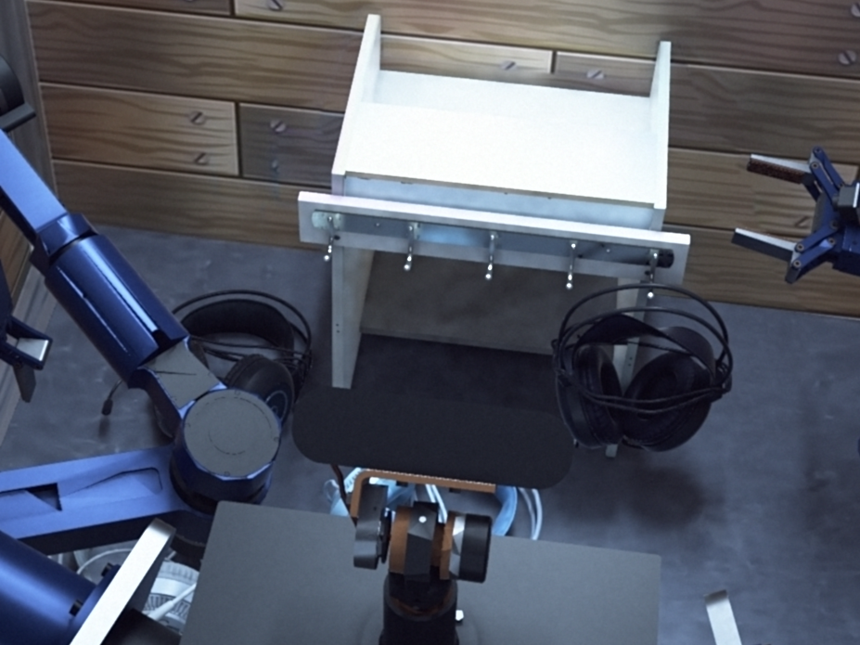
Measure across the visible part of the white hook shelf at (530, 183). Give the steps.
Physical span ≈ 36.6 cm
Edges: (298, 207), (666, 170)
Span in pixels = √((666 − 298)² + (207 − 170)²) = 370 px
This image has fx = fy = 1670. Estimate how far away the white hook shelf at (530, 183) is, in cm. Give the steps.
Depth = focal length × physical span ÷ span in pixels = 1670 × 36.6 ÷ 370 = 165.2 cm
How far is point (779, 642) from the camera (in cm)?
174.5
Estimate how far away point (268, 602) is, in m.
1.029
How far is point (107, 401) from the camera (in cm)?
188.6
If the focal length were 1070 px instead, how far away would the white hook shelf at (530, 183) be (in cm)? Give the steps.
Depth = focal length × physical span ÷ span in pixels = 1070 × 36.6 ÷ 370 = 105.8 cm
